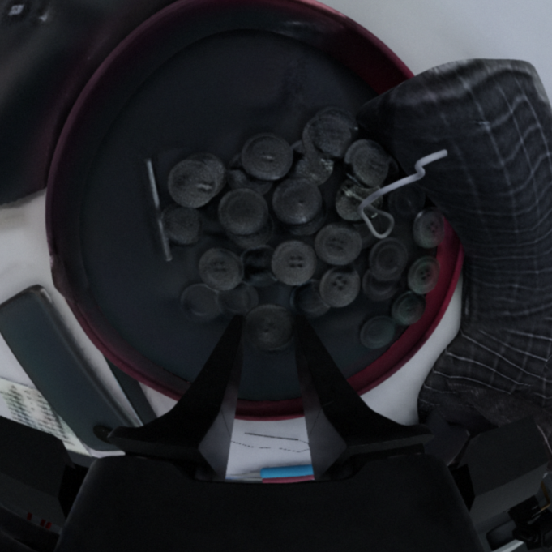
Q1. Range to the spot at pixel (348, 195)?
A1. Approx. 14.3 centimeters

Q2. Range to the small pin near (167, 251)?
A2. Approx. 15.2 centimeters

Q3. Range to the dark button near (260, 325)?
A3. Approx. 14.0 centimeters

